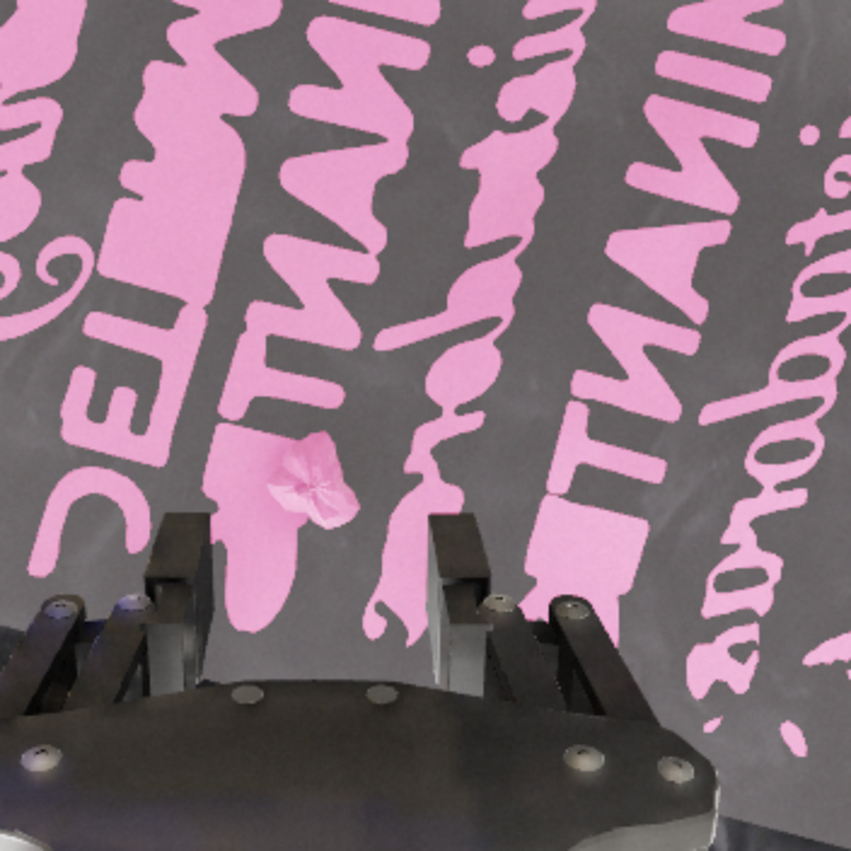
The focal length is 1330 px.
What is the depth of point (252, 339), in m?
0.24
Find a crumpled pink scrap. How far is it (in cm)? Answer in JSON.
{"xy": [325, 491], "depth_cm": 23.6}
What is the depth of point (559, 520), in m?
0.24
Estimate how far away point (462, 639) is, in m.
0.18
